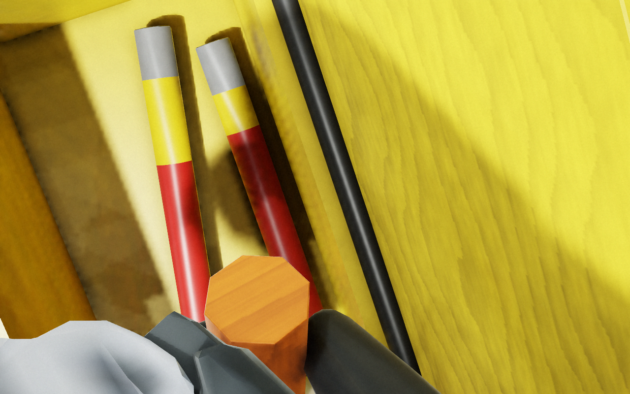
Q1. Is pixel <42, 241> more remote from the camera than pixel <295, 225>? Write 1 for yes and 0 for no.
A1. 0

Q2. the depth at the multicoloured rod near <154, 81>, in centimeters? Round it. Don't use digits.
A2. nineteen centimetres

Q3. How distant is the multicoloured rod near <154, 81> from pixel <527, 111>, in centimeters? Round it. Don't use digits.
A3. thirteen centimetres

